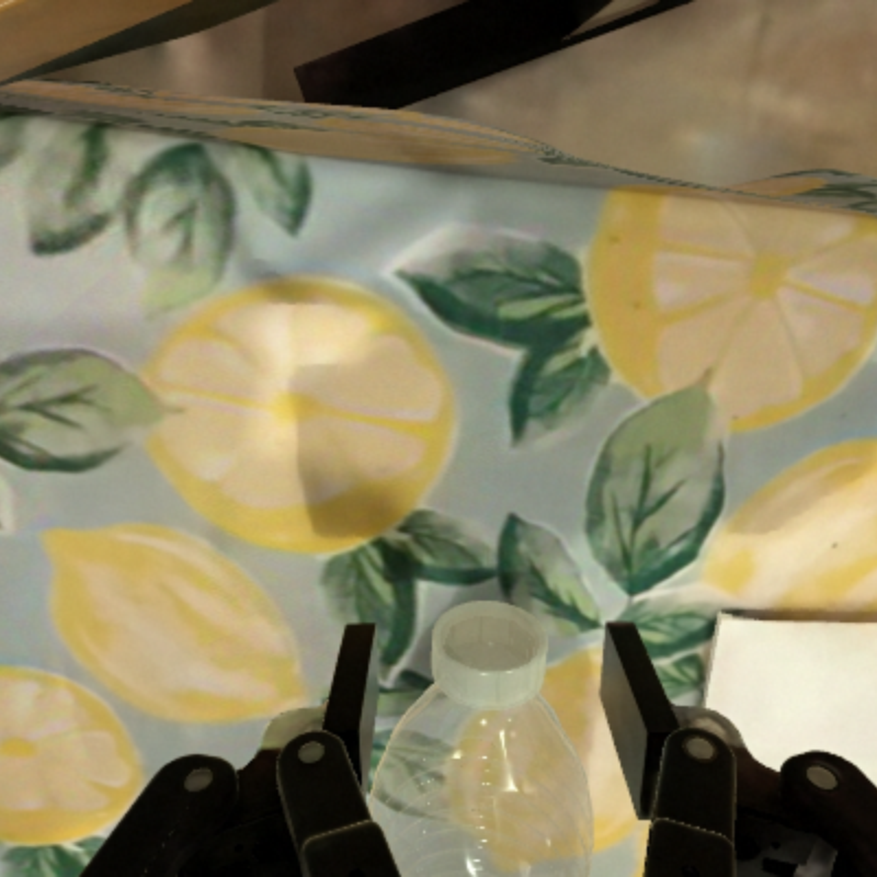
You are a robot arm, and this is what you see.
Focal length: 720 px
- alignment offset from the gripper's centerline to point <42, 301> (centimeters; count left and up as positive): (11, 8)
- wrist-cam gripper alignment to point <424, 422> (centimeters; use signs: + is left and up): (2, 5)
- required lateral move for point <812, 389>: right
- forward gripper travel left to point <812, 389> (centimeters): 3
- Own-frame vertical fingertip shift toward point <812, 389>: up
